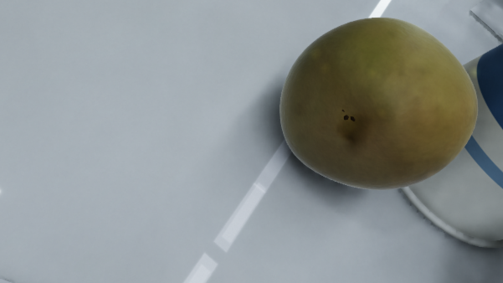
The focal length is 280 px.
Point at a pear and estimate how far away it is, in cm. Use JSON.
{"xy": [354, 112], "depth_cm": 8.7}
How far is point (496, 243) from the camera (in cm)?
13.1
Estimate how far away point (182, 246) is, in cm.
10.3
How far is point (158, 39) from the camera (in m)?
0.147
